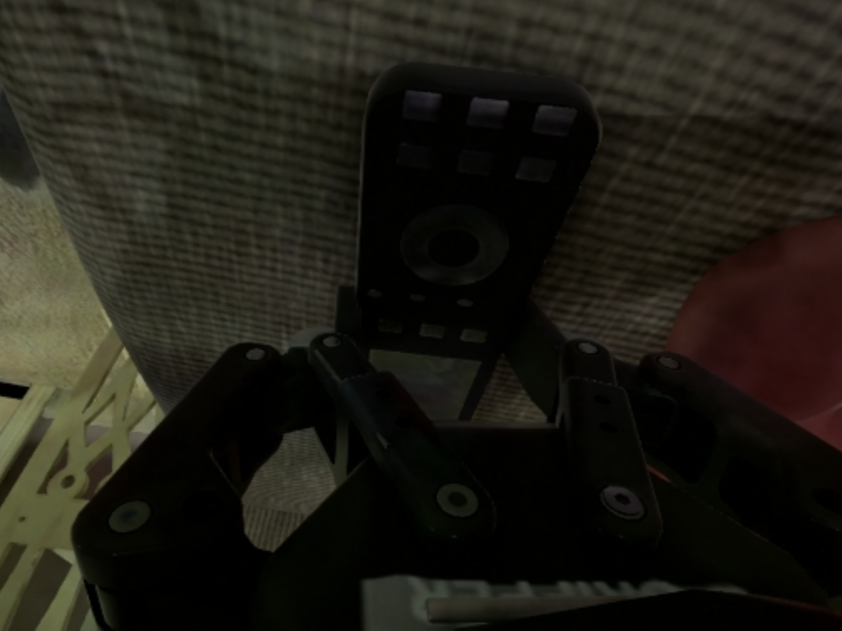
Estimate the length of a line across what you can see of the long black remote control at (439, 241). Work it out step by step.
Physical size ≈ 5.2 cm
Edge pixels: (358, 233), (548, 254)
Size in pixels = √((548 − 358)² + (254 − 233)²) = 191 px
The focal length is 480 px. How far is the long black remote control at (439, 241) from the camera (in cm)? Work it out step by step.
Depth = focal length × physical size / size in pixels = 480 × 5.2 / 191 = 13.1 cm
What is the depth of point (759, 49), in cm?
10.8
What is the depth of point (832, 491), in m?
0.083
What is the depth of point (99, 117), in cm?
14.3
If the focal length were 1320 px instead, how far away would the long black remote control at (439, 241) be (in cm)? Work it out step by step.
Depth = focal length × physical size / size in pixels = 1320 × 5.2 / 191 = 35.9 cm
